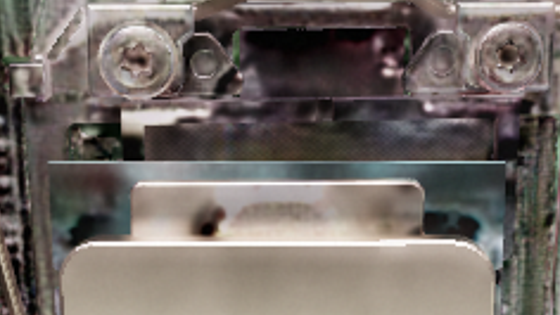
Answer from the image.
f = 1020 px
### Does the spot at (312, 93) lie beyond 60 millimeters of the camera?
Yes.

### Has the spot at (259, 195) got more than 40 millimeters of space between it and the camera?
Yes.

### Distance of the spot at (281, 204) from the lens (mm)?
99 millimeters.

### Straight-line distance, the spot at (172, 98) to the spot at (312, 93) (mm)?
18 millimeters.

